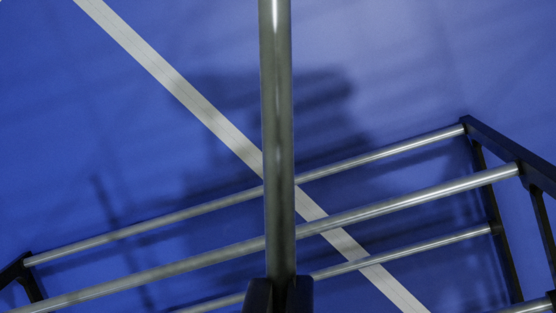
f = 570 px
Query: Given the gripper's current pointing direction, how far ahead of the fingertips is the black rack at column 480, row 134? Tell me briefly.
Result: Around 10.3 in forward.
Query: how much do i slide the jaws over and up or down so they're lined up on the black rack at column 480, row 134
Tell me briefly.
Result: Slide 4.9 in to the right and 0.3 in up.
